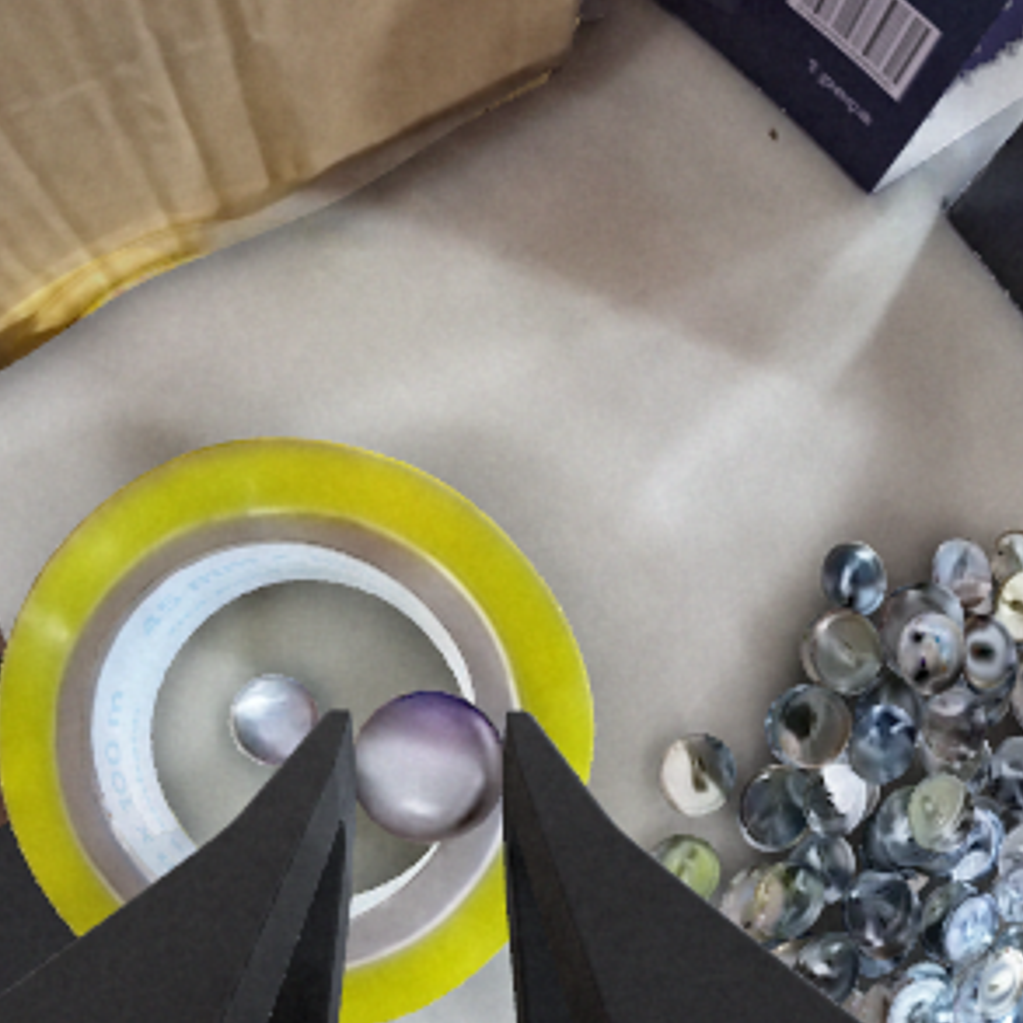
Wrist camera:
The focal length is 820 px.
the glossy lilac-grey disc located at column 420, row 787 span across (cm): 2.0
